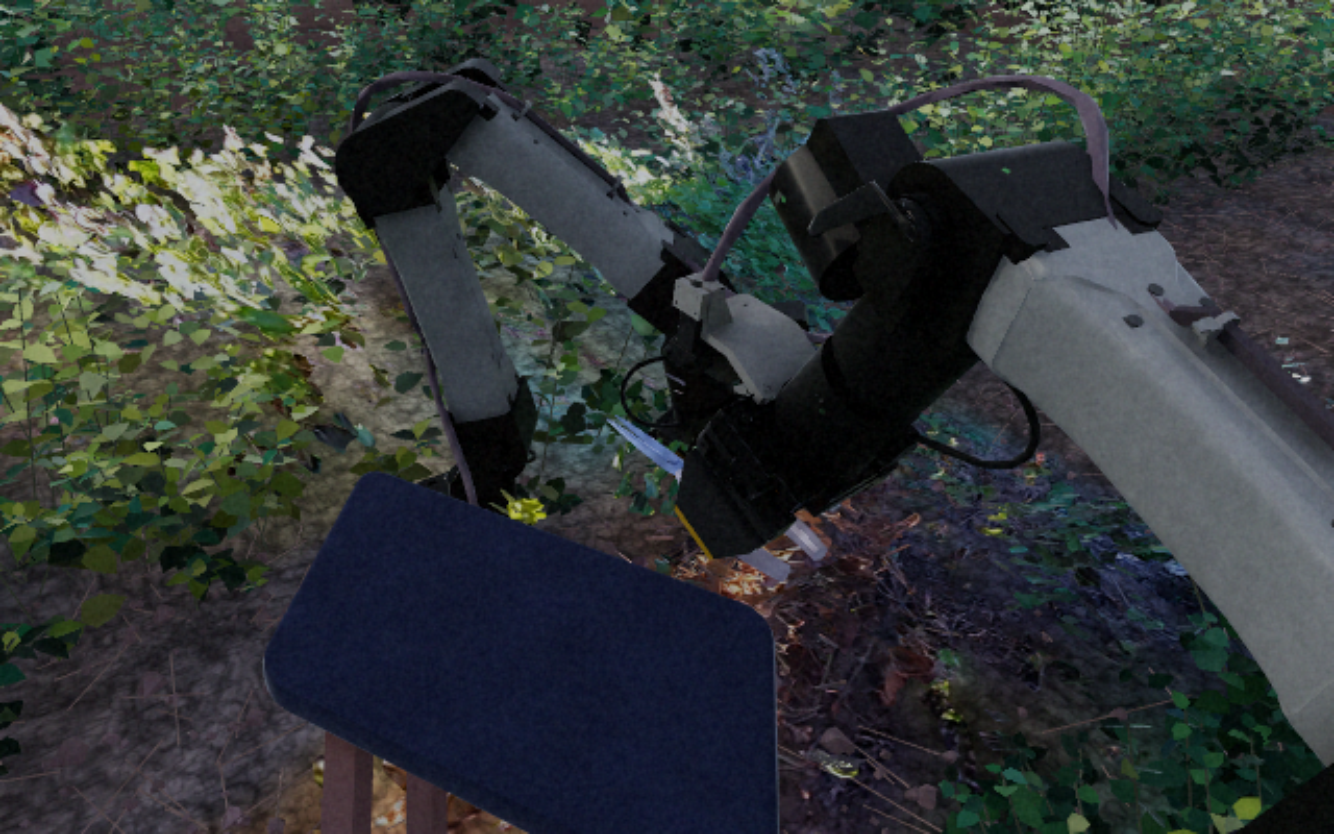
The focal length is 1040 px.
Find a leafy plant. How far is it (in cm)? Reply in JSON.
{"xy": [511, 253], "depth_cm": 101.5}
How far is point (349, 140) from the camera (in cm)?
75.4
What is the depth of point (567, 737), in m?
0.498
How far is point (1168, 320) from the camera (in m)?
0.333
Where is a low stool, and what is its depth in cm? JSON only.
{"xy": [399, 651], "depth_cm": 54.5}
